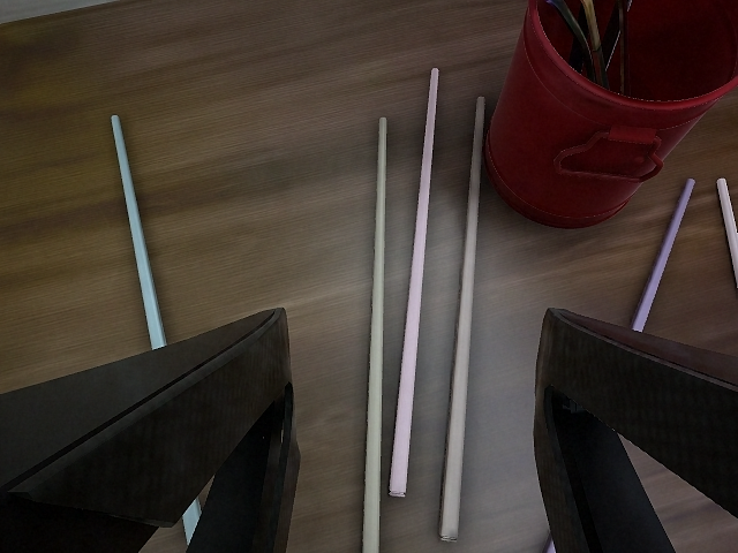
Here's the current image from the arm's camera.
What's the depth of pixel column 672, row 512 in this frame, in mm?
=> 263 millimeters
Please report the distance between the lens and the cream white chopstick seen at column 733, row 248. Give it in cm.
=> 30.0 centimeters
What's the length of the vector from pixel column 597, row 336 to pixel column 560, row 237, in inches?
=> 10.1 inches
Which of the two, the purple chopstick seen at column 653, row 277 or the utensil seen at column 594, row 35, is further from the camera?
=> the purple chopstick
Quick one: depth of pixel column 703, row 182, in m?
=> 0.316 meters
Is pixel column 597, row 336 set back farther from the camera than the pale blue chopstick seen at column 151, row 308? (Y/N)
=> N
